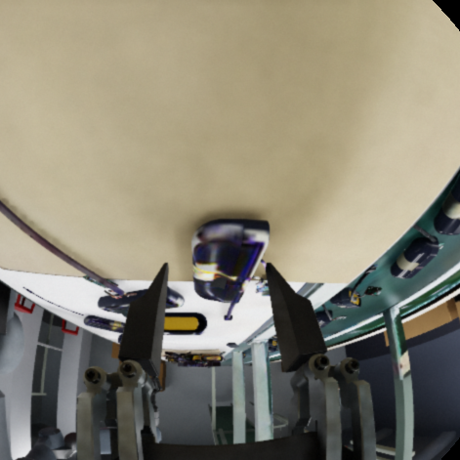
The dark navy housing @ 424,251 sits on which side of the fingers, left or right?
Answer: right
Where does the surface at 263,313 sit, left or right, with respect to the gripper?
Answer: right
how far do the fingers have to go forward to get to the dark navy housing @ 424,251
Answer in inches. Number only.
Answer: 1.6
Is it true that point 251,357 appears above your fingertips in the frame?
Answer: no
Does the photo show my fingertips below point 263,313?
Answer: no
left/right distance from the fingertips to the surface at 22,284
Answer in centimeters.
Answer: 24.4 to the left
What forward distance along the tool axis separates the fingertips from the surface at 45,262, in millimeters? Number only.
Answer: 25
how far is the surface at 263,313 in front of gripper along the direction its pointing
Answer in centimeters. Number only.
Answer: 8.2
